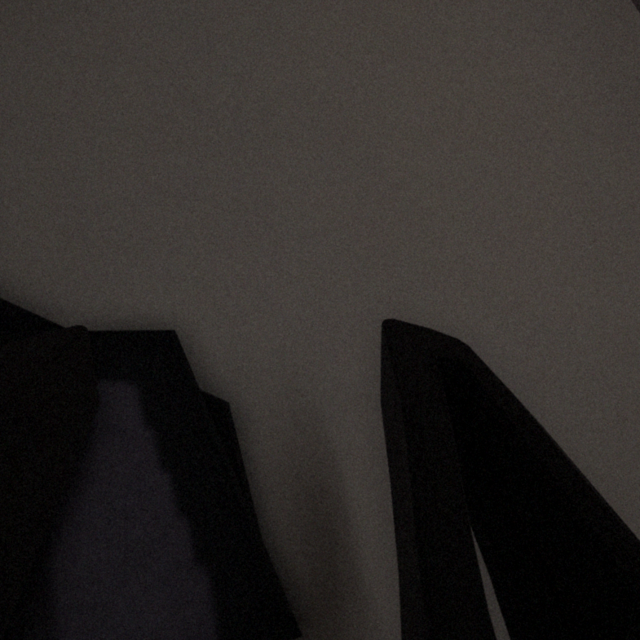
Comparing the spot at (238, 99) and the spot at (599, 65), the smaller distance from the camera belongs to the spot at (238, 99).
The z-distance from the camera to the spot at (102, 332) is 9.2 centimeters.
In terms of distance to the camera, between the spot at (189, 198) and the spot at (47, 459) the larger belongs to the spot at (189, 198).
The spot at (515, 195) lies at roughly 13.9 centimeters from the camera.
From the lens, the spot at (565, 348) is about 12.2 centimeters away.
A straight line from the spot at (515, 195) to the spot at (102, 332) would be 8.5 centimeters long.
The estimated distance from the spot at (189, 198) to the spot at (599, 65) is 10.9 centimeters.
